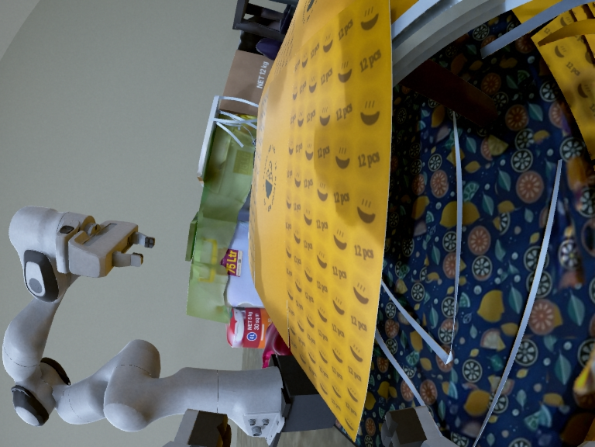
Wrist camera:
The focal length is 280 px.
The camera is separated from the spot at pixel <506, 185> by 288 mm.
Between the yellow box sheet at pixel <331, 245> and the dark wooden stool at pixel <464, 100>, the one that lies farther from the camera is the dark wooden stool.
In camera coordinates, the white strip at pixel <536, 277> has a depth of 225 mm.
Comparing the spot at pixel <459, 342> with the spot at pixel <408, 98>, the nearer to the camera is the spot at pixel <459, 342>.
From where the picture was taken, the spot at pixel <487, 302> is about 289 mm away.
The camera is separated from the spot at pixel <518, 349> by 227 mm.
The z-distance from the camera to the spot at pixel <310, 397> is 532 mm.
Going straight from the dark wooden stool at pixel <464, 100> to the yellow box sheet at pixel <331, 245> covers 255 mm.
